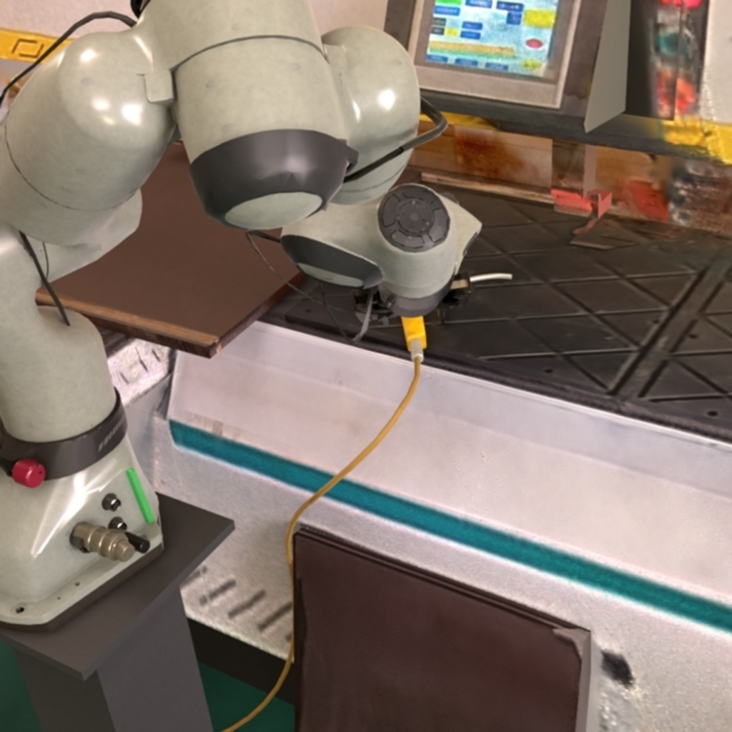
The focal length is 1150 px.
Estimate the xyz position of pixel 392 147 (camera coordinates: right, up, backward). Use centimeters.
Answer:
(2.0, 16.6, -87.9)

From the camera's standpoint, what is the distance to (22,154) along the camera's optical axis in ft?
2.69

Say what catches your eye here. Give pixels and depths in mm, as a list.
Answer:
- yellow air hose [350,467]: 1389 mm
- yellow air blow gun [416,347]: 1450 mm

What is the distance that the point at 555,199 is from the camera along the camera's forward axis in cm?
162.2

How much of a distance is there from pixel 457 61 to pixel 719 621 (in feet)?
2.31

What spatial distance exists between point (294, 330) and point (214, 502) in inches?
12.31

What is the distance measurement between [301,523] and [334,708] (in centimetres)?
28.2

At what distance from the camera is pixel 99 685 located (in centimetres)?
116.3

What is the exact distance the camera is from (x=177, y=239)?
1.76 m

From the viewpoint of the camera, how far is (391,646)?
5.184 ft

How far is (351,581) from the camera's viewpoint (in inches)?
62.33

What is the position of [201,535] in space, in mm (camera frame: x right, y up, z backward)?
(-169, -175, -1193)

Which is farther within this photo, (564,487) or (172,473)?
(172,473)

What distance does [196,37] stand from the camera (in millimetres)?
766

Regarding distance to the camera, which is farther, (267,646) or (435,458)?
(267,646)

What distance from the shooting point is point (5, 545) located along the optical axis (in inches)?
42.63

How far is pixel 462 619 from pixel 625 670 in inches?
8.42
